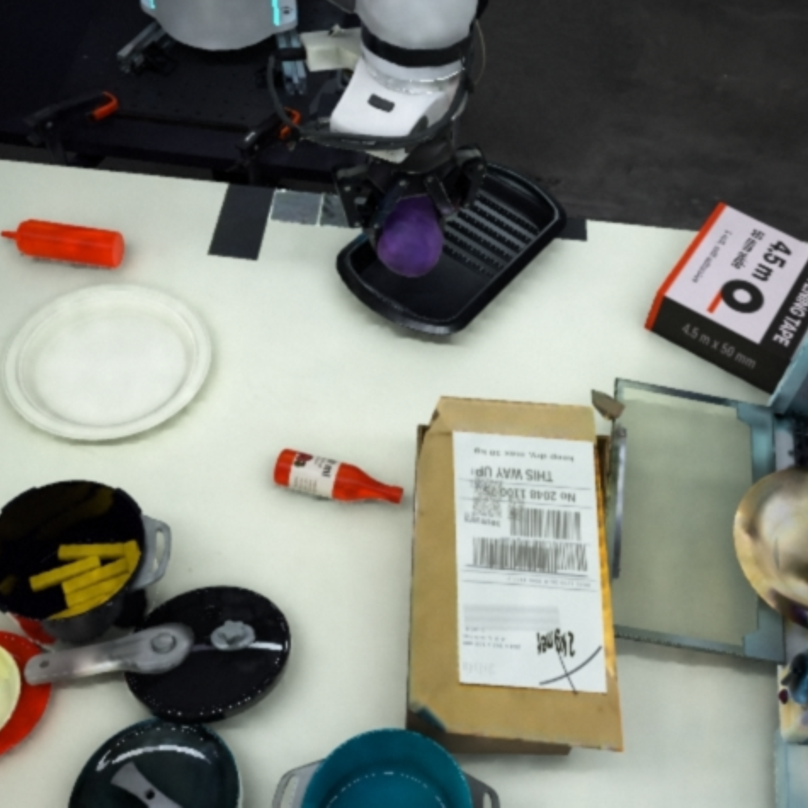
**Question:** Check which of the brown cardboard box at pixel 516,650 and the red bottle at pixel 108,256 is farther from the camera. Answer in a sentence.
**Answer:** The red bottle is further.

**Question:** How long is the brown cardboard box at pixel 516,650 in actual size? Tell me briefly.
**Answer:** Around 10.6 inches, longest side.

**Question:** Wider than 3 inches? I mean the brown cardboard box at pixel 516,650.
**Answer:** yes

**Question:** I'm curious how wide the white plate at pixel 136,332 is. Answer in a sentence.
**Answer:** That'd be about 7.0 inches.

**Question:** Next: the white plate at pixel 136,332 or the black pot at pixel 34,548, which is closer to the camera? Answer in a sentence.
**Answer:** Pretty sure it's the black pot.

